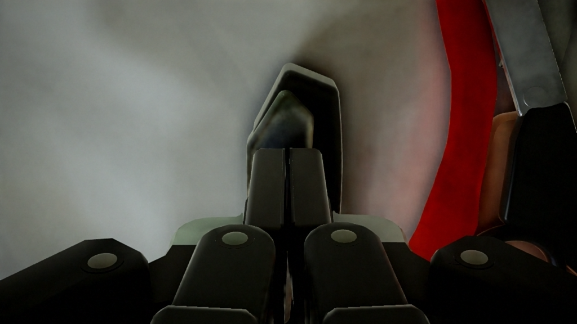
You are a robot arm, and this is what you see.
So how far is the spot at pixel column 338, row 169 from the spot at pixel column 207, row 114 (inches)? 1.5 inches.
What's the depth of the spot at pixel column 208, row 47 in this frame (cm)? 15.5 centimetres.
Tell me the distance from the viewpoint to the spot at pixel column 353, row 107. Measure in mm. 159 millimetres.
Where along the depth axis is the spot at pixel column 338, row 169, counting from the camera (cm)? 14.8 centimetres.
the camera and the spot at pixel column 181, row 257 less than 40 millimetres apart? No.
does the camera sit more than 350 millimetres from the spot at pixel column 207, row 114 No.
